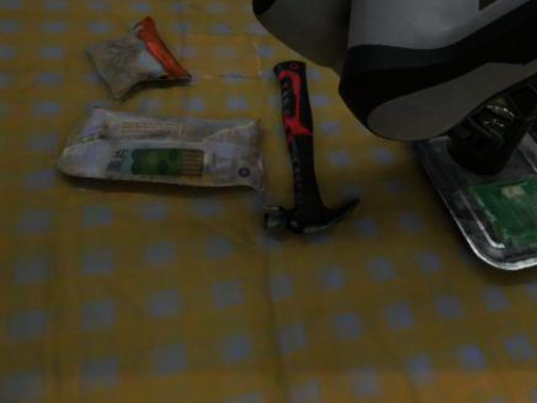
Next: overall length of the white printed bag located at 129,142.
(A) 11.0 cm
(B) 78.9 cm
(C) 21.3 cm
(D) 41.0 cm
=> C
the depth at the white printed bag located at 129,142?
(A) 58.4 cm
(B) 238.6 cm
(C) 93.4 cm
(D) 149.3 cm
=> A
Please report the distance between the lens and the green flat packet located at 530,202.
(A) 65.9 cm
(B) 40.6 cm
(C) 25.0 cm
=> A
